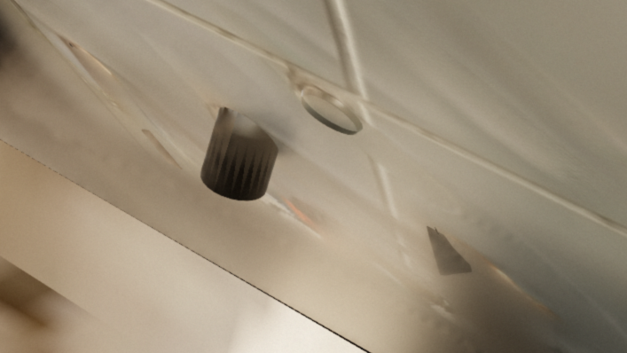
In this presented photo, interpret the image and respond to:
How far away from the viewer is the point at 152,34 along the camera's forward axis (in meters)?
0.584

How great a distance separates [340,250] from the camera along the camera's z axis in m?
0.853

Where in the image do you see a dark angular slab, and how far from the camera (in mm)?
(440, 250), 653 mm

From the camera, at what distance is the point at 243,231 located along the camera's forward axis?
3.458 feet

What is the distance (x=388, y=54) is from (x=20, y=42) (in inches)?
19.27

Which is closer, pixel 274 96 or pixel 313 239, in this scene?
pixel 274 96

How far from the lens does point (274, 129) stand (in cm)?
61.9

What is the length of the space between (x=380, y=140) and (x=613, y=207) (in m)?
0.138

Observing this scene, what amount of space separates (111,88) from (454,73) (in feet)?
1.451

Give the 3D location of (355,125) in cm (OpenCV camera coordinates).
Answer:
(2.2, -2.6, 51.4)

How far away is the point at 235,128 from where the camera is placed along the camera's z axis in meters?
0.638

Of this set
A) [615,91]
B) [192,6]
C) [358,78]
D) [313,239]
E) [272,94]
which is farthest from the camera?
[313,239]

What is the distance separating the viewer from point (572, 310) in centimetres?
60.4

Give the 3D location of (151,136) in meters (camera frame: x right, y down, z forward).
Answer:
(-0.142, -0.035, 0.867)

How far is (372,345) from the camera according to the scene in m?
1.279

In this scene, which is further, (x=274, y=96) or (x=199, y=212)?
(x=199, y=212)

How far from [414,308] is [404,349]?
0.876 ft

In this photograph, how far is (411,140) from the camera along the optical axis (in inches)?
19.53
